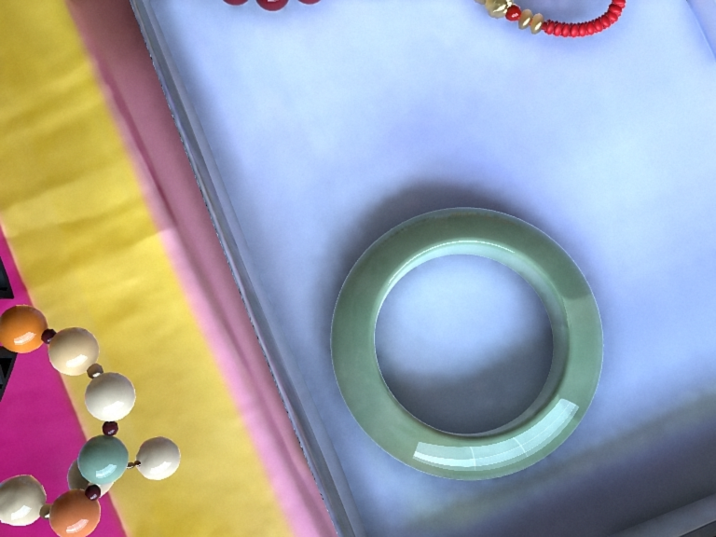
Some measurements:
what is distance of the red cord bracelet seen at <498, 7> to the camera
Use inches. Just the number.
11.1
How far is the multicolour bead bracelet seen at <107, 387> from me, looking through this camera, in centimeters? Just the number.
16.5
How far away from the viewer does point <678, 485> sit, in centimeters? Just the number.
26.7
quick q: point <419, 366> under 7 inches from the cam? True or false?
False.
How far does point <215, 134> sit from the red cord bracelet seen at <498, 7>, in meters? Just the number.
0.103
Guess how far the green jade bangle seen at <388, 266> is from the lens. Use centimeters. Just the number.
25.9
